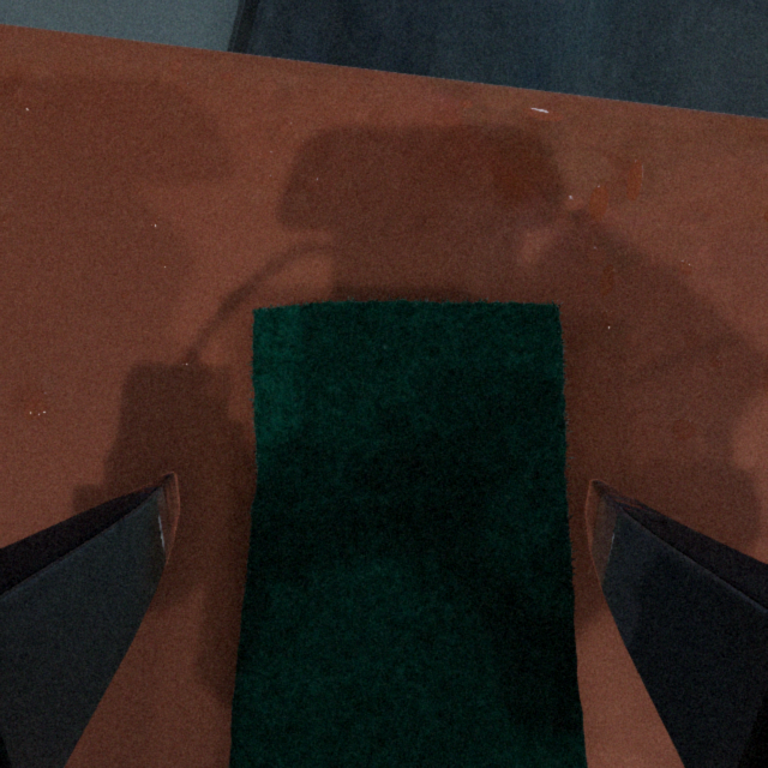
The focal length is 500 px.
point (761, 147) along-axis offset from fingertips - 0.069 meters.
point (534, 103) along-axis offset from fingertips - 0.077 meters.
point (450, 221) along-axis offset from fingertips - 0.060 meters.
wrist-cam TCP alignment to point (761, 147) - 0.110 meters right / 0.077 meters up.
TCP correction for point (450, 221) - 0.019 meters right / 0.057 meters up.
gripper lateral delta to point (534, 103) - 0.045 meters right.
